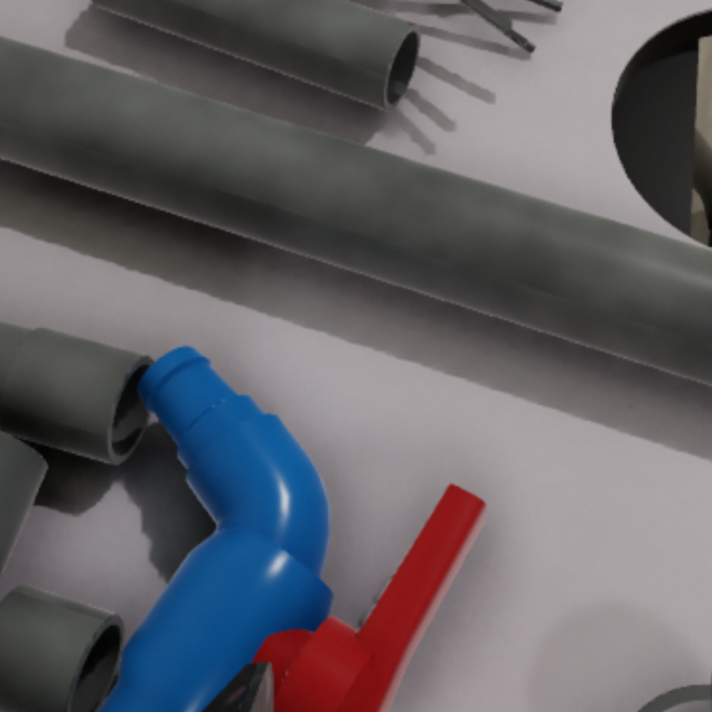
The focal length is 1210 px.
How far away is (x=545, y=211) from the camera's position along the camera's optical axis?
241 millimetres

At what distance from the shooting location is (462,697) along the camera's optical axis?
229 millimetres

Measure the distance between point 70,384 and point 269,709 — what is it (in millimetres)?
112

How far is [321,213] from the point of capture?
247mm

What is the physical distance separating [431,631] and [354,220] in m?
0.08

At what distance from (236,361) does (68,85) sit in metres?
0.07

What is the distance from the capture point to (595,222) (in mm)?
240

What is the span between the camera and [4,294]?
270 millimetres

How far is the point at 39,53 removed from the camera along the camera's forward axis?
26.7 centimetres

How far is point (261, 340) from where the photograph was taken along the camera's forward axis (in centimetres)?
26.1

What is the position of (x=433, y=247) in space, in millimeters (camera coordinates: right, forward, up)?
(16, 242, 22)

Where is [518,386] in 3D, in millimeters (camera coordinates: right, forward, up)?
(34, 253, -6)

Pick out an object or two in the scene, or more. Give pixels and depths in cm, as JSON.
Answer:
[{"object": "long gray pipe", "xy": [479, 228], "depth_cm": 23.9}, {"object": "blue tap", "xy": [280, 489], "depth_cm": 22.2}, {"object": "plain short gray pipe", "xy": [188, 2], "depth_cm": 27.8}]

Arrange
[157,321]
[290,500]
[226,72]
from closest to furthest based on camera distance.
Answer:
[290,500], [157,321], [226,72]

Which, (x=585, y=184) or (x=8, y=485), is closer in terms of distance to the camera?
(x=8, y=485)

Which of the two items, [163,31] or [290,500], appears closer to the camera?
[290,500]

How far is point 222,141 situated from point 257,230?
0.065 feet

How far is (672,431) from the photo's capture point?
0.25 m
